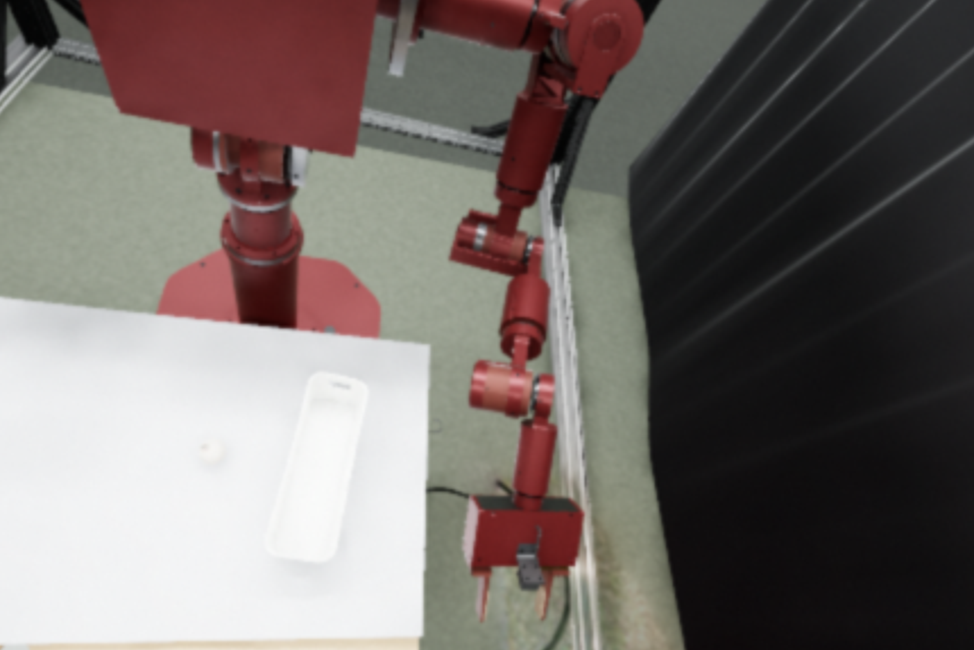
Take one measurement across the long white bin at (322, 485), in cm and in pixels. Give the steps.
Real size: about 28.9 cm
Opposite edges: (297, 558), (335, 374)
Size in the image = sqrt((335 - 297)^2 + (558 - 374)^2) = 188 px
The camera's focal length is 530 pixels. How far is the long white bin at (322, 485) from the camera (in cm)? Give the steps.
Depth = focal length * real size / size in the image = 530 * 28.9 / 188 = 81.5 cm
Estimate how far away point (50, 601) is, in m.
0.72
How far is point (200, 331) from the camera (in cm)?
94.9
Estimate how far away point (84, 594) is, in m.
0.73
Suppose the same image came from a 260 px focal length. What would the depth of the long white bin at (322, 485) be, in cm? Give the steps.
Depth = focal length * real size / size in the image = 260 * 28.9 / 188 = 40.0 cm
